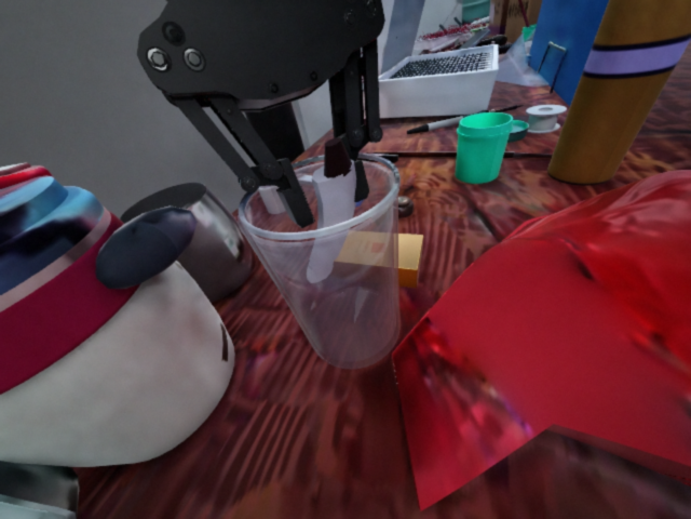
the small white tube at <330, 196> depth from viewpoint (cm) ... 11
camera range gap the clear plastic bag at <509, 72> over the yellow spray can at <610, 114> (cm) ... 44
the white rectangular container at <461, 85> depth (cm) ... 50
